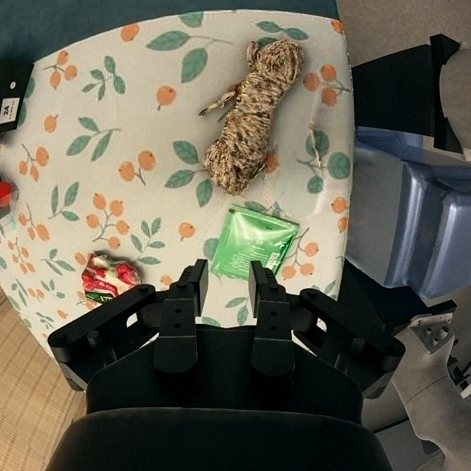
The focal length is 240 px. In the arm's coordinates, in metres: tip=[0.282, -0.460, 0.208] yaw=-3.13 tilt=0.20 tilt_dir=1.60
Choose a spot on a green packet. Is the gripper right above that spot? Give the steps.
Green packet: at (275, 240)
Spot straight below the gripper: (230, 204)
Error right in the picture ≈ 0.057 m
Error up in the picture ≈ -0.043 m
Picture right, in the arm's axes = (cos(yaw), sin(yaw)) = (cos(-3.13), sin(-3.13)) = (-1.000, -0.012)
Picture up, in the arm's axes = (-sin(yaw), cos(yaw)) = (0.012, -1.000)
Move = error right · picture right + error up · picture up = 0.057 · (-1.000, -0.012) + (-0.043) · (0.012, -1.000) = (-0.058, 0.042) m
New position = tip + move = (0.282, -0.460) + (-0.058, 0.042) = (0.224, -0.418) m
Distance to move = √((-0.058)² + 0.042²) = 0.072 m
Lined up (within 0.02 m)? 0.072 ≥ 0.02, so no
